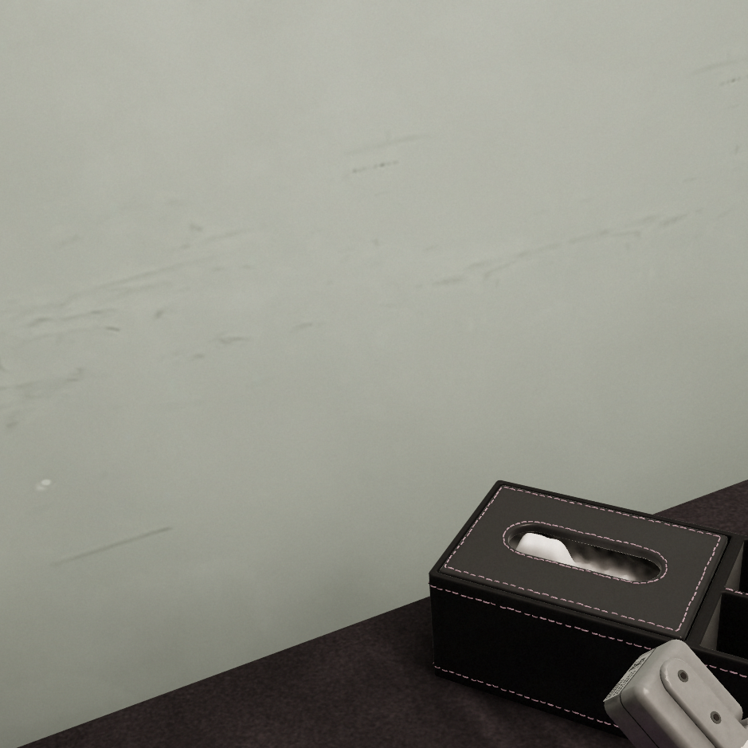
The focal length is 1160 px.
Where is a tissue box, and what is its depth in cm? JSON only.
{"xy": [624, 601], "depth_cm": 75.6}
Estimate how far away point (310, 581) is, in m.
1.221
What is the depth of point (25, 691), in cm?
115.4
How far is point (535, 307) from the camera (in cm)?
117.0
